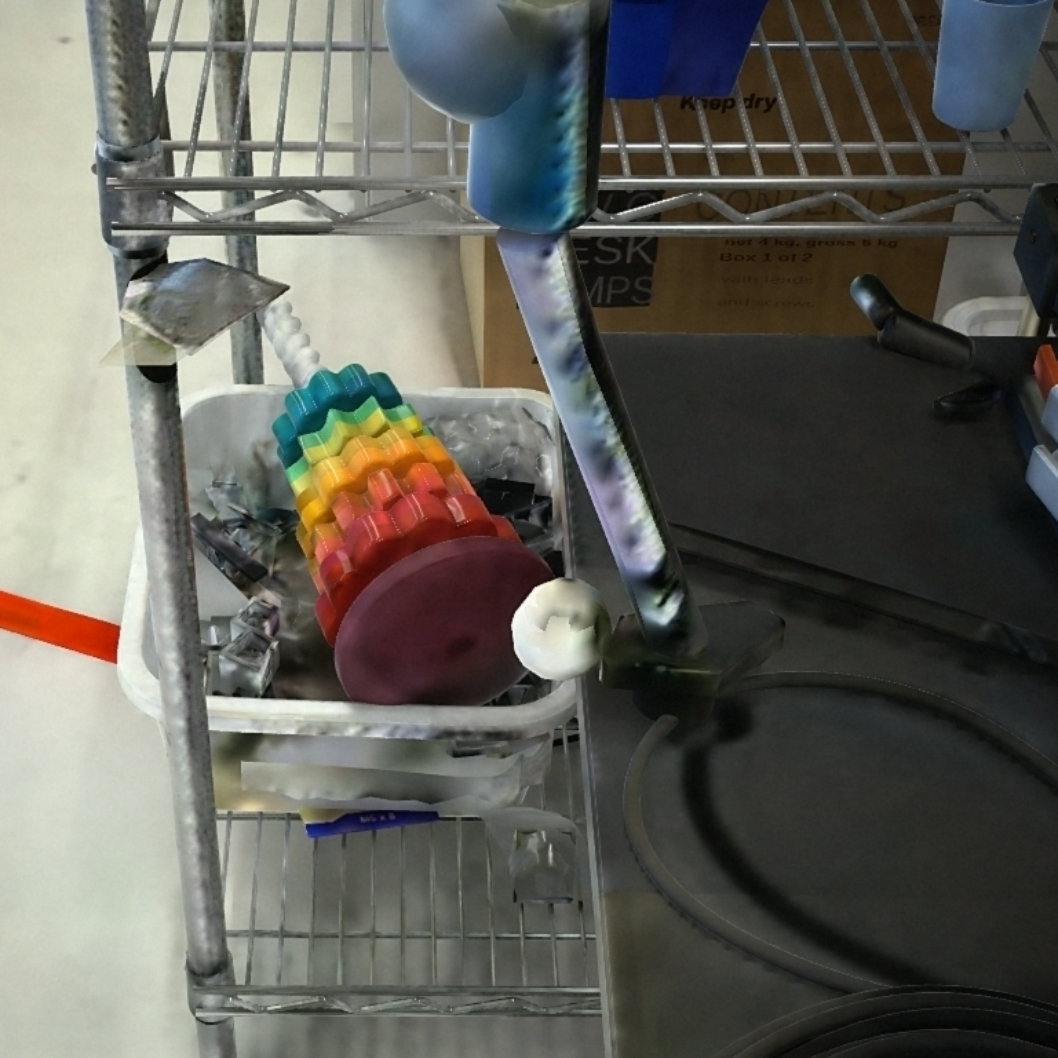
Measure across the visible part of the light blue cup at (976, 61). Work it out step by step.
Physical size ≈ 4.3 cm
Edge pixels: (936, 57), (1033, 68)
Size in pixels = √((1033 - 936)² + (68 - 57)²) = 98 px
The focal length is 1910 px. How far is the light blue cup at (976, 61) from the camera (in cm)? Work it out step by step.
Distance from the camera = focal length · physical size / size in pixels = 1910 · 4.3 / 98 = 83.8 cm
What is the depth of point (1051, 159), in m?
2.131
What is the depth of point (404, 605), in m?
1.182
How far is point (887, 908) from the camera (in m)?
0.501
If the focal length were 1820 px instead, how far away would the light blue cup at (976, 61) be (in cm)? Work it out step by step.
Distance from the camera = focal length · physical size / size in pixels = 1820 · 4.3 / 98 = 79.9 cm
